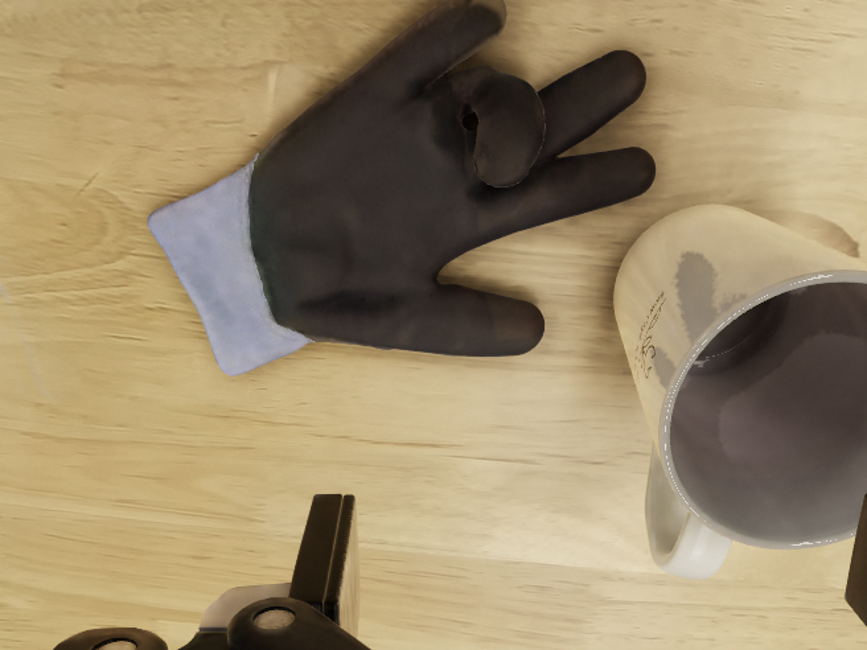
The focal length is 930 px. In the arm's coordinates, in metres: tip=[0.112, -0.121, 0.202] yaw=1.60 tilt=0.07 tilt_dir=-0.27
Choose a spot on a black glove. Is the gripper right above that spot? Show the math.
Black glove: pixel (391, 167)
Going straight down, the gripper lands at: (512, 240)
Gap right in the image ≈ -0.046 m
Gap up in the image ≈ 0.030 m
Image right, in the arm's axes = (cos(yaw), sin(yaw)) = (cos(1.60), sin(1.60)) = (-0.029, 1.000)
Image up, in the arm's axes = (-sin(yaw), cos(yaw)) = (-1.000, -0.029)
Move = gap right × image right + gap up × image up = -0.046 × (-0.029, 1.000) + 0.030 × (-1.000, -0.029) = (-0.029, -0.047) m
New position = tip + move = (0.112, -0.121) + (-0.029, -0.047) = (0.083, -0.168) m
Distance to move = √((-0.029)² + (-0.047)²) = 0.055 m
Lined up (within 0.02 m)? 0.055 ≥ 0.02, so no
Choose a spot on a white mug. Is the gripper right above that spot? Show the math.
White mug: pixel (764, 386)
Going straight down, the gripper lands at: (512, 240)
Gap right in the image ≈ 0.094 m
Gap up in the image ≈ -0.048 m
Image right, in the arm's axes = (cos(yaw), sin(yaw)) = (cos(1.60), sin(1.60)) = (-0.029, 1.000)
Image up, in the arm's axes = (-sin(yaw), cos(yaw)) = (-1.000, -0.029)
Move = gap right × image right + gap up × image up = 0.094 × (-0.029, 1.000) + (-0.048) × (-1.000, -0.029) = (0.045, 0.095) m
New position = tip + move = (0.112, -0.121) + (0.045, 0.095) = (0.157, -0.026) m
Distance to move = √(0.045² + 0.095²) = 0.105 m
Lined up (within 0.02 m)? 0.105 ≥ 0.02, so no
